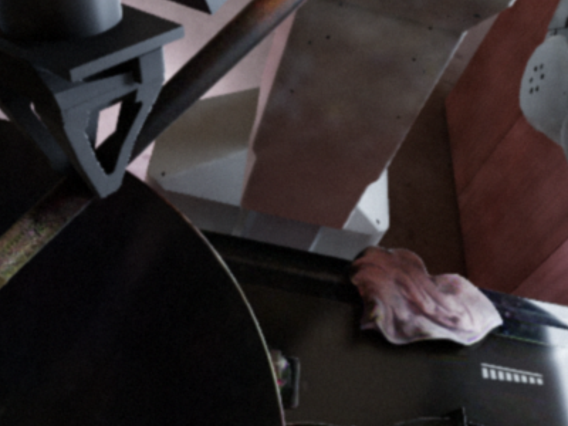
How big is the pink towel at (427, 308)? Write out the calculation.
Physical size: about 14.6 cm
Endpoints: (349, 274), (485, 333)
Size in pixels = sqrt((485 - 349)^2 + (333 - 274)^2) = 148 px
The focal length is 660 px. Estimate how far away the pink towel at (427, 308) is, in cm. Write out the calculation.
Depth = focal length * physical size / size in pixels = 660 * 14.6 / 148 = 65.1 cm
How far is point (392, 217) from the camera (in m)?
1.783
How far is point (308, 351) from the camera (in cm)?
59.4
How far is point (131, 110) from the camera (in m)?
0.349
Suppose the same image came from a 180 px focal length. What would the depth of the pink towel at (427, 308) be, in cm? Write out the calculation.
Depth = focal length * physical size / size in pixels = 180 * 14.6 / 148 = 17.8 cm
